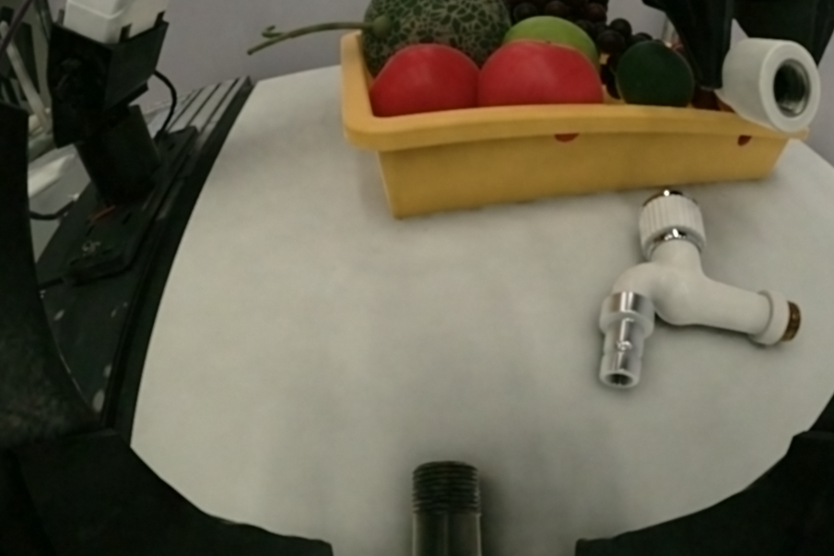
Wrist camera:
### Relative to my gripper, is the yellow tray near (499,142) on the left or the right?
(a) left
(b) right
b

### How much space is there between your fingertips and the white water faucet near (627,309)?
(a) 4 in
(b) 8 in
a

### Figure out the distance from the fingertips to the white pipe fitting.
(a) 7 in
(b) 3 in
a

